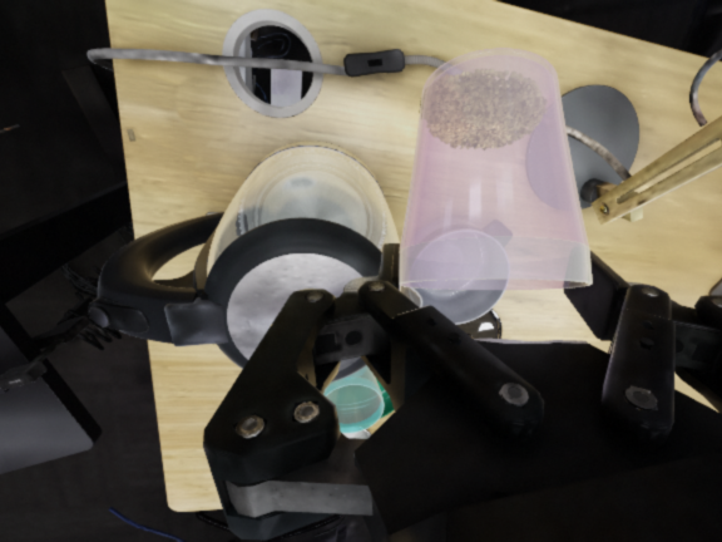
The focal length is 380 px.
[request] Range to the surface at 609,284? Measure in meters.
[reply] 0.120
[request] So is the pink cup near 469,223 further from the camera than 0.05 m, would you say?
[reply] Yep.
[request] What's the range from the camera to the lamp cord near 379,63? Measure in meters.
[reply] 0.373
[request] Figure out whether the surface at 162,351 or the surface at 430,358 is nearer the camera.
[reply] surface at 430,358
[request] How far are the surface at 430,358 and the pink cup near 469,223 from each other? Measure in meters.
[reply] 0.052
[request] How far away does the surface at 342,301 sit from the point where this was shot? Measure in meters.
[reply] 0.123
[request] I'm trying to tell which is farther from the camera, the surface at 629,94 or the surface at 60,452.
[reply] surface at 60,452
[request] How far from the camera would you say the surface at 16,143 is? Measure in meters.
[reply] 1.141
